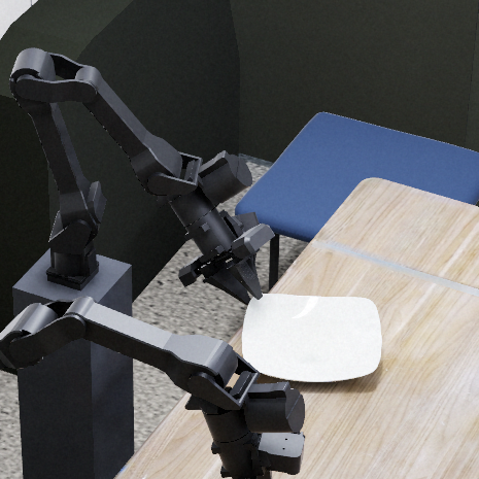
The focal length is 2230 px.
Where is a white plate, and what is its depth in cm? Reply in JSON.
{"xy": [303, 322], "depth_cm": 344.1}
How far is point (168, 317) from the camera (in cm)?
489.4
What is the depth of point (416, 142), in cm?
461.9
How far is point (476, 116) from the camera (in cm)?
498.9
